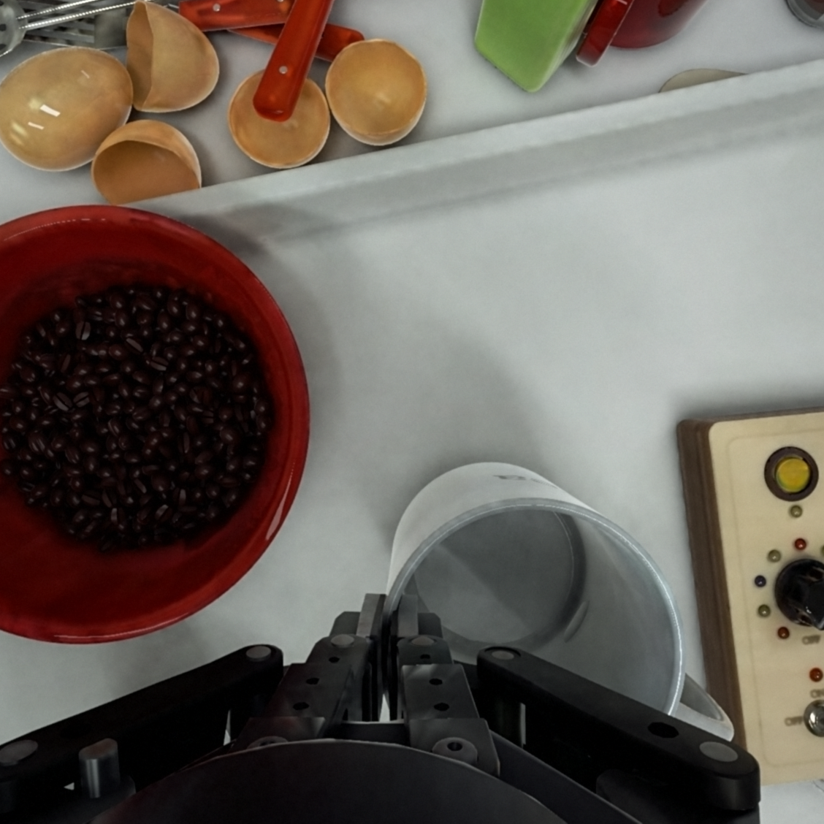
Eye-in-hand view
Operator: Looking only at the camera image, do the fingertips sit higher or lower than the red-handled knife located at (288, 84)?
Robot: Lower
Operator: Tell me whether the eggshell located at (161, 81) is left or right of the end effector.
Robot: Left
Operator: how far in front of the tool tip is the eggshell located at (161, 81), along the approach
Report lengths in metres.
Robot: 0.067 m
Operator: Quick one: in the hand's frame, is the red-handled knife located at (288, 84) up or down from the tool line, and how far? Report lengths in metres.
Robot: 0.198 m up
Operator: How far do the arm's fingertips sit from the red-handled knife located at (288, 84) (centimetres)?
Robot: 21.3 cm
